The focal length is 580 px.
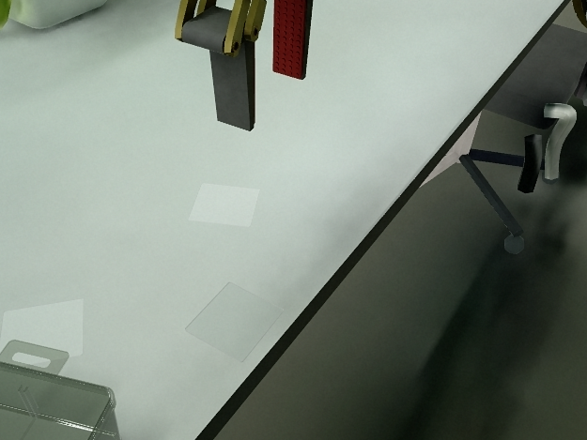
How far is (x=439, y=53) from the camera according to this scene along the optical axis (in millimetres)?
712

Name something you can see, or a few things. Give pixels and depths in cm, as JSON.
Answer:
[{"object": "small translucent rectangle", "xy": [239, 204], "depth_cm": 49.2}]

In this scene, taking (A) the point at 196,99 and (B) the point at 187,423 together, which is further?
(A) the point at 196,99

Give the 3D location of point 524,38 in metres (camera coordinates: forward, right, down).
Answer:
(0.755, 0.306, -0.240)

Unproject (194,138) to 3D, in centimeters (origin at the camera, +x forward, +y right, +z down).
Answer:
(56.1, -9.5, -7.9)

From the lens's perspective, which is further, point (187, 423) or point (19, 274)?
point (19, 274)

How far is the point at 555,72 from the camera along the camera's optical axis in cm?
129.9

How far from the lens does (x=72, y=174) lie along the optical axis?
51.4cm

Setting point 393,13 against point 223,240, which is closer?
point 223,240

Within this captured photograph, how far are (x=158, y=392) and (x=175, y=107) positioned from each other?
1.071 ft

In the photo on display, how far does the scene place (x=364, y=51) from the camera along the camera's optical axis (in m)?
0.71

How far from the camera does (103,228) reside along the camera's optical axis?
46.7 cm

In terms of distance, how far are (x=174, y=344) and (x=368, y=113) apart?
331 mm

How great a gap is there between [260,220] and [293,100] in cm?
19.0

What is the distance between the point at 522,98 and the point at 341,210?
88.5 centimetres

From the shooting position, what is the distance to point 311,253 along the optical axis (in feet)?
1.49

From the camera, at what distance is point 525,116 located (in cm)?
122.0

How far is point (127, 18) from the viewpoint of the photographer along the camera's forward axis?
0.74m
